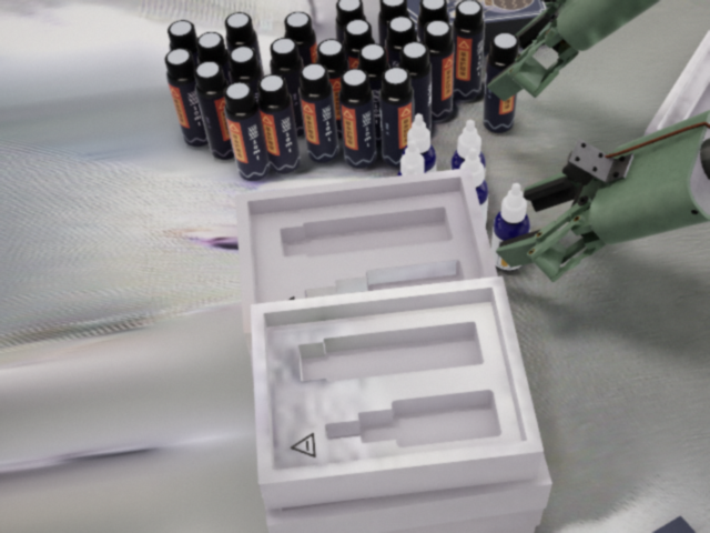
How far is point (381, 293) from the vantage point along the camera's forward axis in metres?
0.677

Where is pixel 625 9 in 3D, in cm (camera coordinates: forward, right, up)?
(79.8, 21.8, 20.8)

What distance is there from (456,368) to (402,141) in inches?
14.62

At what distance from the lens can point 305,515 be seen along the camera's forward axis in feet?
2.057

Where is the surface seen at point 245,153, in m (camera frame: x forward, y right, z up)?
(0.974, -0.108, 0.111)

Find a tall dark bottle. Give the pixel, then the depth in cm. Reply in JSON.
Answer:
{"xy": [355, 147], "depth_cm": 98.4}

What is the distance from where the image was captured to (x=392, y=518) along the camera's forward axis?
64.0 cm

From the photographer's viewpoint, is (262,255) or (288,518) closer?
(288,518)

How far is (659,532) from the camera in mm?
725

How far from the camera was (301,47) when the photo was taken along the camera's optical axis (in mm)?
992

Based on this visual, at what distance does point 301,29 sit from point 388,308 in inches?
15.83

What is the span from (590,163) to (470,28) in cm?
26.2

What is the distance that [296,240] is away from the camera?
2.637 ft

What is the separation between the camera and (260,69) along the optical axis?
97.2cm

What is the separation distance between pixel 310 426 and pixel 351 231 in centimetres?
21.5

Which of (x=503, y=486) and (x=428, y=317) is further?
(x=428, y=317)

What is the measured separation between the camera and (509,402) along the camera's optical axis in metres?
0.642

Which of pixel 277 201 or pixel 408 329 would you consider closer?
pixel 408 329
